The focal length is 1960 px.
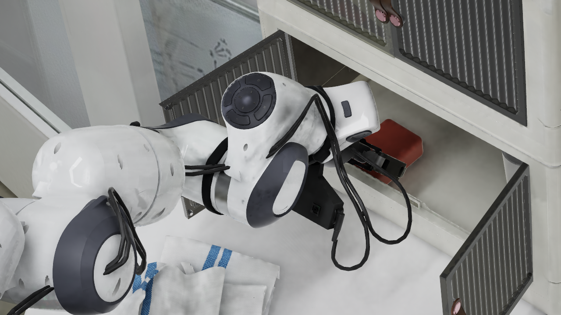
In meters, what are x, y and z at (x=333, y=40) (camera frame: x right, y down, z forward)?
(0.063, -0.140, 2.344)

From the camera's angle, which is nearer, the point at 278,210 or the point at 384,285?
the point at 278,210

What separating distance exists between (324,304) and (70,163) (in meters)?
0.541

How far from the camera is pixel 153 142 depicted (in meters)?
2.081

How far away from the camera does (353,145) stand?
2415 millimetres

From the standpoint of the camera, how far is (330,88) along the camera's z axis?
236.8 centimetres

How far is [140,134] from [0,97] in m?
1.336

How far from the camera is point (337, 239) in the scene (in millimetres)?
2385

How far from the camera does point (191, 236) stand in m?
2.537

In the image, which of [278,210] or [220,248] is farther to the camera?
[220,248]

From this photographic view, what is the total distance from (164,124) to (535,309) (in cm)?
50.6

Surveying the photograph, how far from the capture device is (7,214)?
188.8 centimetres

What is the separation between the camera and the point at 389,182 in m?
2.545

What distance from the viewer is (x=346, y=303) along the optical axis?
242.9 centimetres

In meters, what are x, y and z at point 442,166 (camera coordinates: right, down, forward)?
(0.212, 0.011, 2.561)

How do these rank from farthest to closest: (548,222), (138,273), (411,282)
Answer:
(411,282) → (548,222) → (138,273)

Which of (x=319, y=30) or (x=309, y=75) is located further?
(x=309, y=75)

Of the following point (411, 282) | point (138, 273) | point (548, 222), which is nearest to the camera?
point (138, 273)

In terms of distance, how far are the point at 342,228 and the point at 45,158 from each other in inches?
23.75

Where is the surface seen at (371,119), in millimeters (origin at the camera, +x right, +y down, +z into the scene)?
(109, -45, 2345)

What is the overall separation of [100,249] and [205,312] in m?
0.468

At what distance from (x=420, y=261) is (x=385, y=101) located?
0.286 m

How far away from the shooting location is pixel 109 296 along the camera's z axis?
1935 mm
